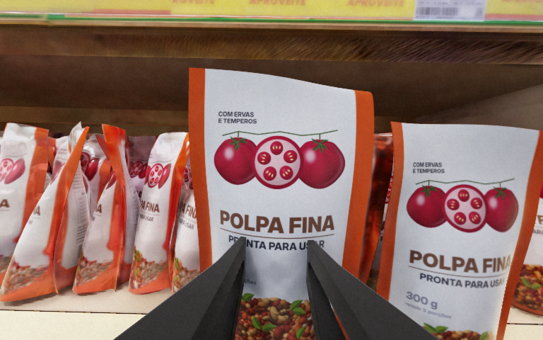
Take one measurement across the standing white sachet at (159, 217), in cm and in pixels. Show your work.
Actual size ≈ 17.8 cm
Edge pixels: (148, 293), (173, 132)
Apparent size = √((173 - 148)² + (293 - 132)²) = 163 px
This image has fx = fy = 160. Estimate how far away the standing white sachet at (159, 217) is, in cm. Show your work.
Distance from the camera = focal length × actual size / apparent size = 160 × 17.8 / 163 = 17.5 cm
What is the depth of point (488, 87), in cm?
41.7
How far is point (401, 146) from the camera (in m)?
0.10
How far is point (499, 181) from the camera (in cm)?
11.0
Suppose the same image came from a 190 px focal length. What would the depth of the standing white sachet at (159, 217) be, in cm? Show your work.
Distance from the camera = focal length × actual size / apparent size = 190 × 17.8 / 163 = 20.7 cm
